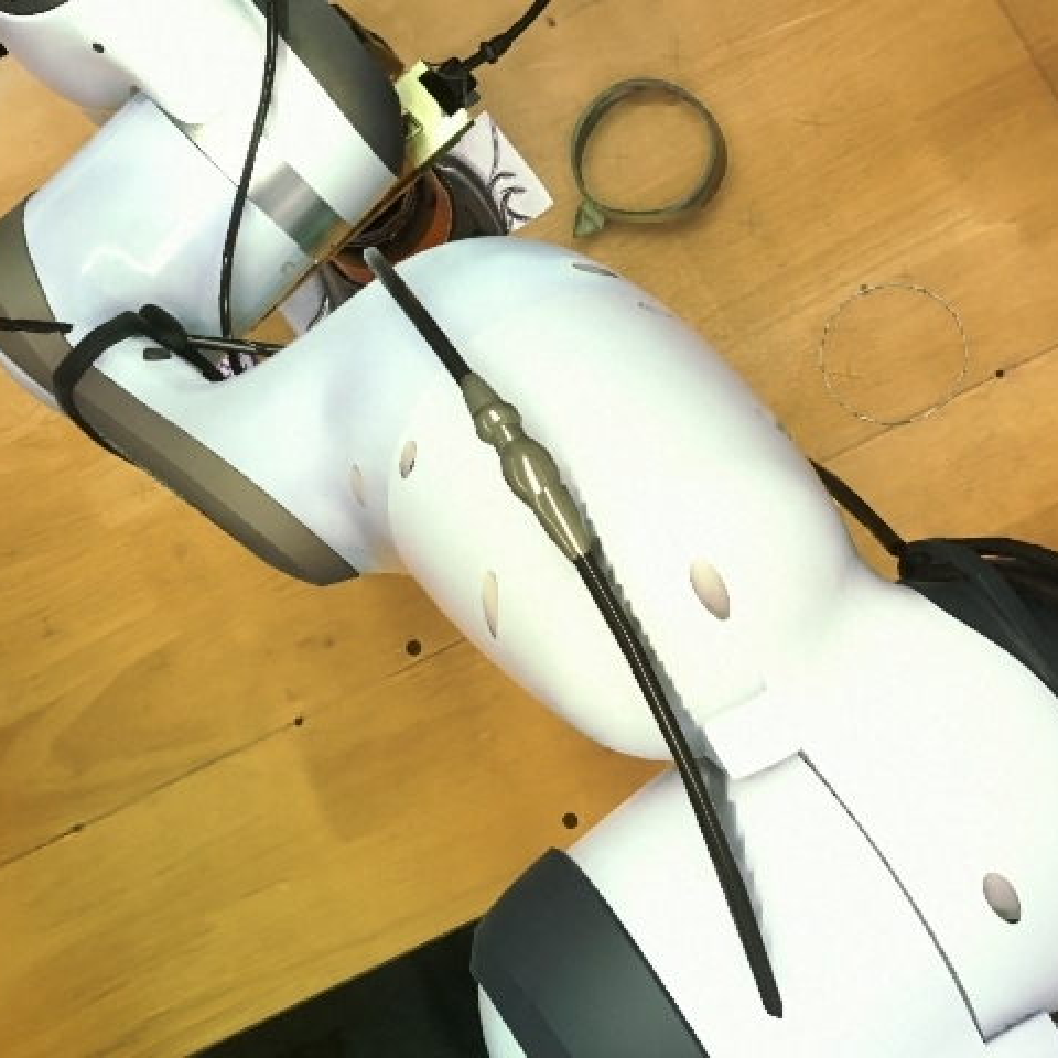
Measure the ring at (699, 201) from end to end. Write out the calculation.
True span ≈ 8.6 cm
Endpoints: (571, 164), (722, 138)
Apparent span = √((722 - 571)² + (164 - 138)²) = 153 px
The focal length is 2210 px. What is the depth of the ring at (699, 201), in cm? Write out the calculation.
Depth = focal length × true span / apparent span = 2210 × 8.6 / 153 = 124.2 cm
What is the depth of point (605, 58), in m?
1.278
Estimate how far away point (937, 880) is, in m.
0.554
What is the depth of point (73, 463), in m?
1.309
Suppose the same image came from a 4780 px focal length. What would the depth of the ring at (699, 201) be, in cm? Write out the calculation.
Depth = focal length × true span / apparent span = 4780 × 8.6 / 153 = 268.7 cm
